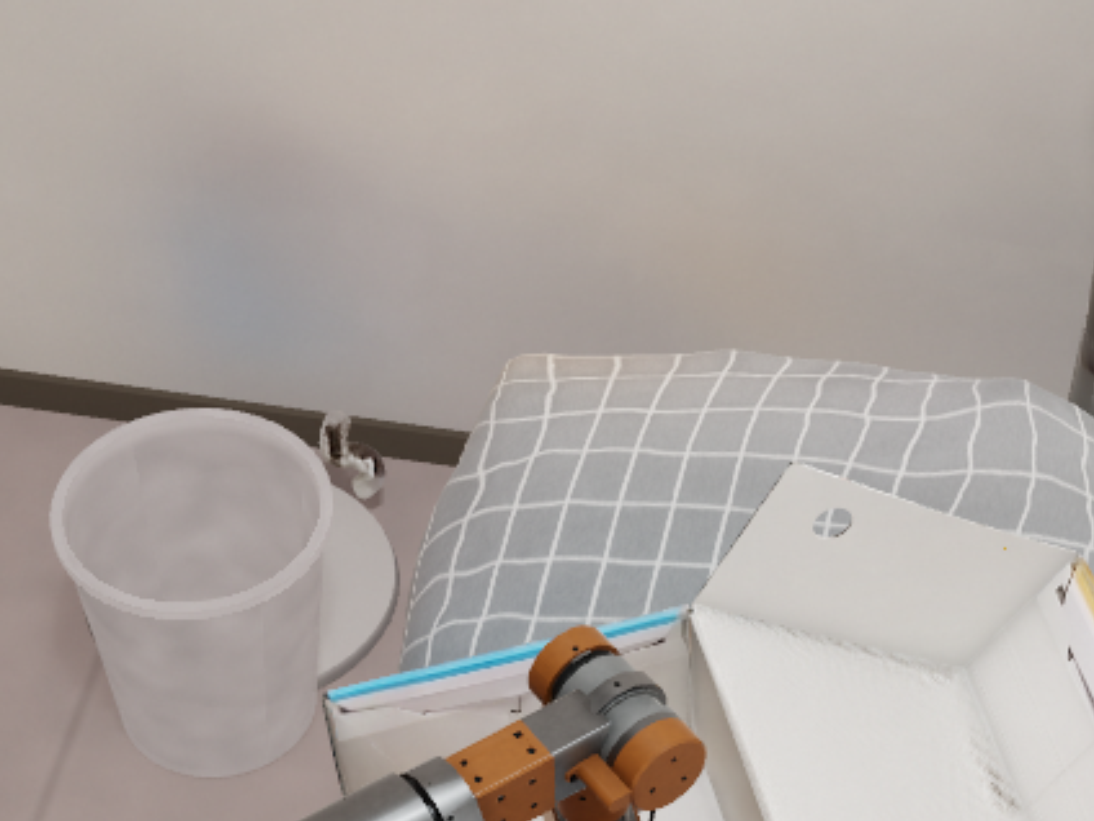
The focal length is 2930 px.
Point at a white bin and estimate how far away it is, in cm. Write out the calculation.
Pixel: (207, 512)
Edges: (190, 407), (190, 773)
Size in the image = 773 - 407 = 366 px
Real size ~ 31.4 cm
Distance = focal length * real size / size in the image = 2930 * 31.4 / 366 = 251.4 cm
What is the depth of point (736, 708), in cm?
175.7
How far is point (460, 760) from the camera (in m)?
1.403
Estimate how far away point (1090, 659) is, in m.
1.854
